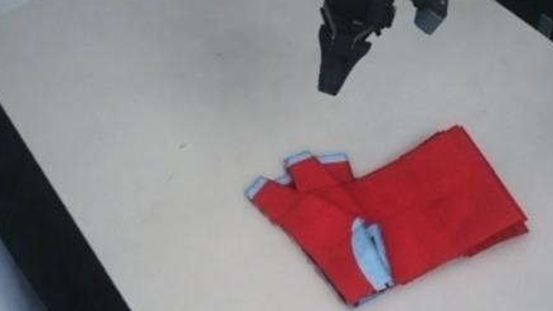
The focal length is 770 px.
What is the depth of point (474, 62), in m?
1.085
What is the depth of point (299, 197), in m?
0.981
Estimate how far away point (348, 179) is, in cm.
99.2
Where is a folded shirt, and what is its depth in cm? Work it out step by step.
Position in the image: (363, 261)
Opposite edges: (297, 244), (487, 159)
Apparent size = √((487 - 297)² + (244 - 159)²) = 208 px
Physical size ≈ 25.2 cm
Distance from the camera = focal length · physical size / apparent size = 770 · 25.2 / 208 = 93.3 cm
